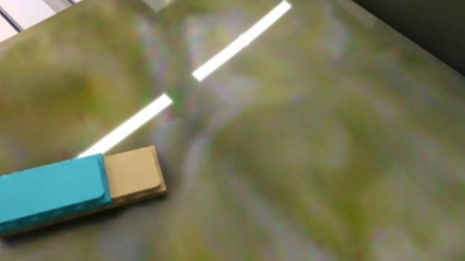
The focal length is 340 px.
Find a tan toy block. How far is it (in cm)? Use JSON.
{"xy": [133, 176], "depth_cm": 10.2}
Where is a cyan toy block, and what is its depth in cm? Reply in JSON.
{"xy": [14, 198], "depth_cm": 9.3}
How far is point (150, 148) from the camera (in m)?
0.107
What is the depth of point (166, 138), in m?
0.115
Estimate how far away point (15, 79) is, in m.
0.120
